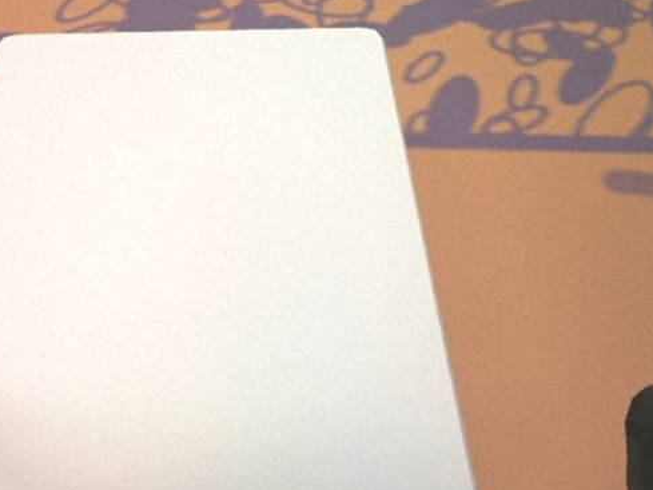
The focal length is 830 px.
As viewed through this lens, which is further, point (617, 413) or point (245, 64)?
point (617, 413)

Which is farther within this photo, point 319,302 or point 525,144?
point 525,144

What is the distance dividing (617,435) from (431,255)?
0.06 metres

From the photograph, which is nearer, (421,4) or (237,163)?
(237,163)

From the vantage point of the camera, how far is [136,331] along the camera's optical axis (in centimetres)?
12.4

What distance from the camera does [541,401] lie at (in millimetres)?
197

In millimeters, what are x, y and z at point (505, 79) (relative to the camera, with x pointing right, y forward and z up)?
(59, 280, 55)

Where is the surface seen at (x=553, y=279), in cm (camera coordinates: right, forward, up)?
(5.9, 22.2, -0.9)

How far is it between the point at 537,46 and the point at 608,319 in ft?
0.39

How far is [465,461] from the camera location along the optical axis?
112 mm

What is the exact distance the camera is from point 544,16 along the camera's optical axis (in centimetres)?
30.6

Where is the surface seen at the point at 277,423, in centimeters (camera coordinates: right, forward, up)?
(-0.7, 11.4, -2.4)

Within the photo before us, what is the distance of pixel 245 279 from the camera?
131 mm

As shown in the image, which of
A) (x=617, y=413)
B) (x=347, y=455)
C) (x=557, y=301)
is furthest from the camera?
(x=557, y=301)

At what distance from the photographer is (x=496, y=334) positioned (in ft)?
0.69

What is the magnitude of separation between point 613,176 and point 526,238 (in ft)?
0.13

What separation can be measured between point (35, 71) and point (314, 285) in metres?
0.08

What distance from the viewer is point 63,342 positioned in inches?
4.78

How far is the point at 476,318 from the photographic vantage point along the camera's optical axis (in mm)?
212

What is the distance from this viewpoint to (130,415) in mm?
114

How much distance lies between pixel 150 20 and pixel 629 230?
17.8cm

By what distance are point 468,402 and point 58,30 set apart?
0.20m

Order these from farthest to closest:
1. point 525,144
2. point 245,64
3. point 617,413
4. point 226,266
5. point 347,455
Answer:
1. point 525,144
2. point 617,413
3. point 245,64
4. point 226,266
5. point 347,455
